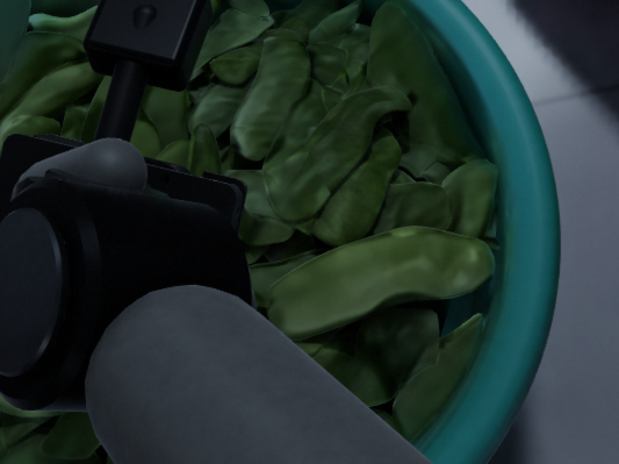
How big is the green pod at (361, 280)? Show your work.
Real size: about 11.8 cm
Endpoints: (270, 306), (487, 245)
Size in pixels = sqrt((487 - 270)^2 + (306 - 245)^2) = 225 px
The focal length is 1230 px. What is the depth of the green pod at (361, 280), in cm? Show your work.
Depth = focal length * real size / size in pixels = 1230 * 11.8 / 225 = 64.5 cm
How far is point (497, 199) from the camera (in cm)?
66.4
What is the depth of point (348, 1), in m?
0.712
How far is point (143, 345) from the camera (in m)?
0.303
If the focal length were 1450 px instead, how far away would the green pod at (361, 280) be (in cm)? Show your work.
Depth = focal length * real size / size in pixels = 1450 * 11.8 / 225 = 76.0 cm
